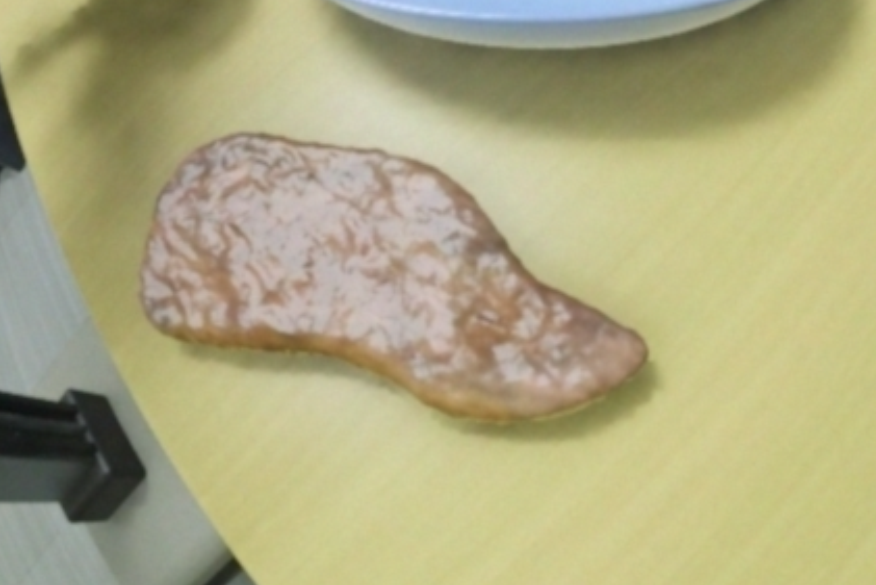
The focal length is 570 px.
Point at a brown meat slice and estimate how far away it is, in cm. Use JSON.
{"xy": [396, 261], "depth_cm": 13.4}
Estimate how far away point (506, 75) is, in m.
0.160
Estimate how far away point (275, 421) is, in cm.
14.3
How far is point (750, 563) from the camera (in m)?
0.120
